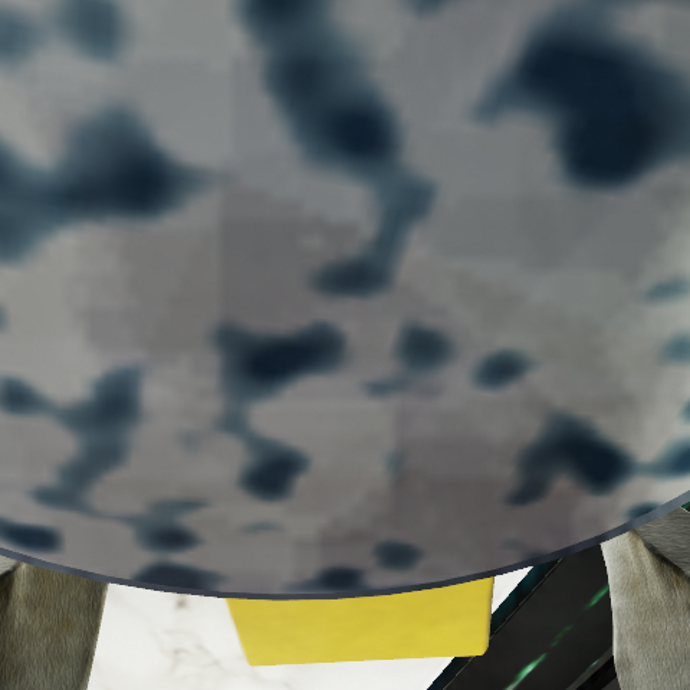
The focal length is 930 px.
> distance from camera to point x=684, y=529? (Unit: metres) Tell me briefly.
Looks like 0.109 metres.
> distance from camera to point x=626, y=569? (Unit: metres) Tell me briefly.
Looks like 0.121 metres.
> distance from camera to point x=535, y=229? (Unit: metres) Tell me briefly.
Looks like 0.040 metres.
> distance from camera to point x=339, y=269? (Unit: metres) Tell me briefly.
Looks like 0.042 metres.
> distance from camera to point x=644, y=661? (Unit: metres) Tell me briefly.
Looks like 0.116 metres.
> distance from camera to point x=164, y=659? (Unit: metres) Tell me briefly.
Looks like 0.215 metres.
